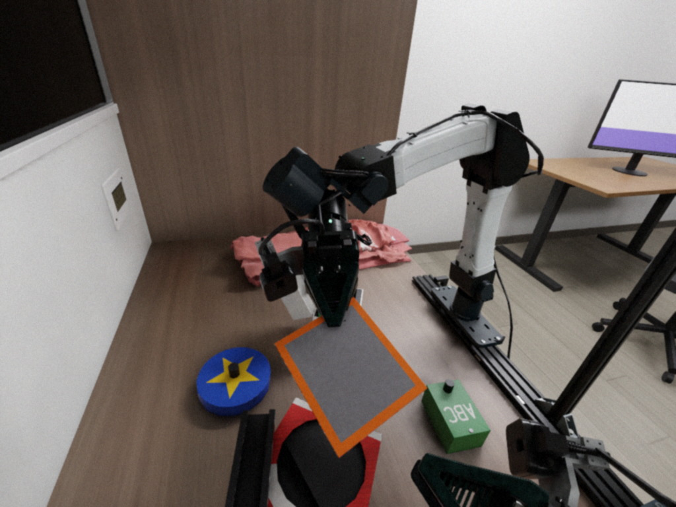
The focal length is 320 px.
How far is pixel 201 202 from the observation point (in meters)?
1.000

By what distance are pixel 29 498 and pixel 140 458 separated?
0.401 feet

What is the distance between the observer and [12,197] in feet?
1.389

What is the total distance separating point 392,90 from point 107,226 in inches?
33.93

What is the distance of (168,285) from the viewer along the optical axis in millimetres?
841

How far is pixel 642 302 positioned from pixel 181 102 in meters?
1.036

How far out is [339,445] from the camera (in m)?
0.279

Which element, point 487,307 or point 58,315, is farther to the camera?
point 487,307

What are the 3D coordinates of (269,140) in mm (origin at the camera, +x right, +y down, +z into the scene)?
(-207, -341, 963)

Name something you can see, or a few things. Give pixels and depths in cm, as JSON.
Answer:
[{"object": "letter box", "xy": [449, 410], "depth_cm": 53.2}, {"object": "round lid", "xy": [237, 381], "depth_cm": 57.6}, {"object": "round tin", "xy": [247, 406], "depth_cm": 55.1}, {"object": "plate", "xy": [375, 387], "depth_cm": 31.0}]

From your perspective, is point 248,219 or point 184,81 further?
point 248,219

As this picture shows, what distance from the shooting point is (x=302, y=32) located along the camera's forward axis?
0.845 metres

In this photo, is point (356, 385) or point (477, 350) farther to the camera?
point (477, 350)

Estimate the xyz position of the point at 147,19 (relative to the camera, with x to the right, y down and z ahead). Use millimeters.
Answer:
(-447, -549, 747)

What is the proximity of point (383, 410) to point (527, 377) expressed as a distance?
164.4 cm

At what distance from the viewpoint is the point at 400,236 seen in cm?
113.4

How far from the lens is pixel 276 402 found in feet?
1.896

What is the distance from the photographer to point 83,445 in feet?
1.626
